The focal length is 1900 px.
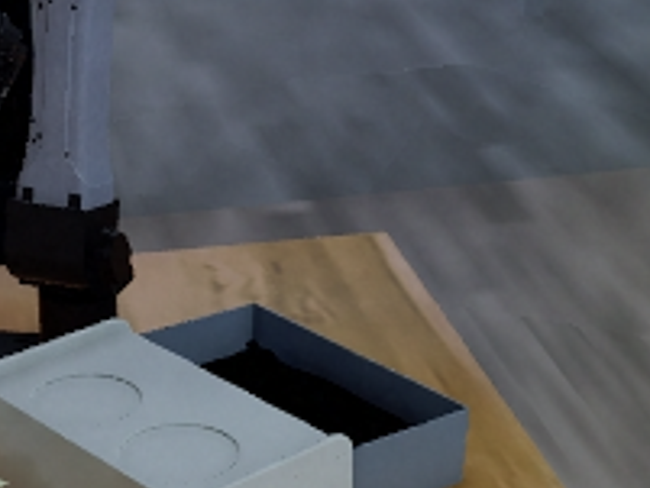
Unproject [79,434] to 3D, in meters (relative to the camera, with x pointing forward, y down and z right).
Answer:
(1.264, 0.128, -0.164)

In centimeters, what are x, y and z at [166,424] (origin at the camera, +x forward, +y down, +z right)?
(127.8, 12.2, -10.7)

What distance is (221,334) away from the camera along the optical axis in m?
1.480

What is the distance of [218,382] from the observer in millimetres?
1333

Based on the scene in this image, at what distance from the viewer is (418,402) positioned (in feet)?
4.496

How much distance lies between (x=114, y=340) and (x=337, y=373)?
0.171m

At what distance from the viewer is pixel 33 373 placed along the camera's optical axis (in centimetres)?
134.5

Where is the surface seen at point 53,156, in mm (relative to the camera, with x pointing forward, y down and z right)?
(1411, -65, -202)

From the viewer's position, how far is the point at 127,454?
124.5 cm

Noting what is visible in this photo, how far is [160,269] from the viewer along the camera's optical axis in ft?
5.556

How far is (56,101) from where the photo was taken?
4.602ft

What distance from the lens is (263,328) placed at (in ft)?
4.885

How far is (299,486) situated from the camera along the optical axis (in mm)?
1229
